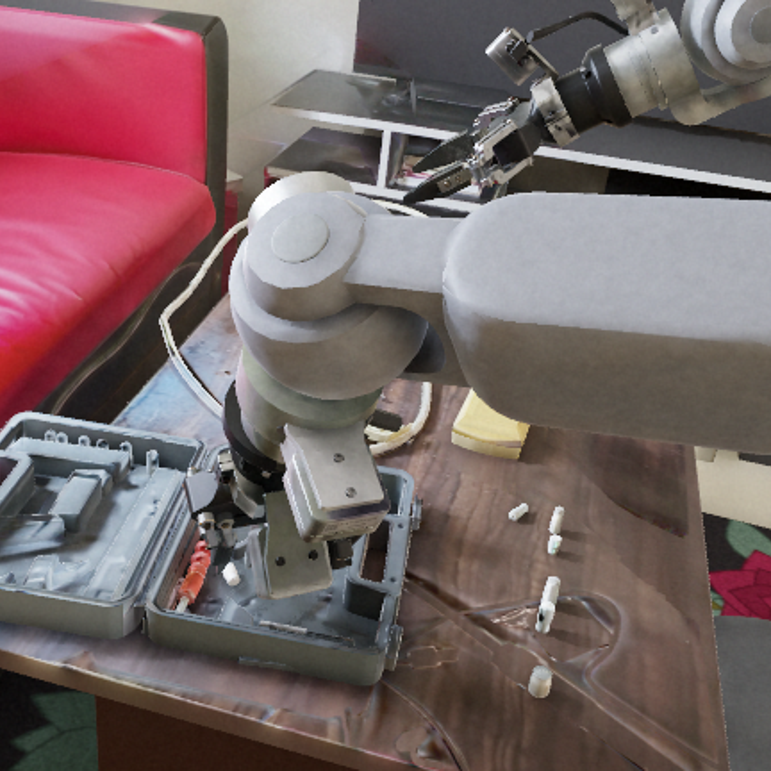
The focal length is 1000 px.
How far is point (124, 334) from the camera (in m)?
1.378
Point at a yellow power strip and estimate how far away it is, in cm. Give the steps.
Location: (459, 432)
Endpoints: (451, 434), (519, 451)
Size in the image = √((519 − 451)² + (451 − 434)²) = 70 px
Actual size ≈ 6.2 cm
Depth = focal length × actual size ÷ size in the image = 1000 × 6.2 ÷ 70 = 88.6 cm
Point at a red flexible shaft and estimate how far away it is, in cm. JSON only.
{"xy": [184, 598], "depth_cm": 69.1}
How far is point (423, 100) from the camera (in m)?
1.736
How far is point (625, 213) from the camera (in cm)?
39.5
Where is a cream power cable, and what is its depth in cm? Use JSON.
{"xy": [166, 327], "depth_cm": 105.0}
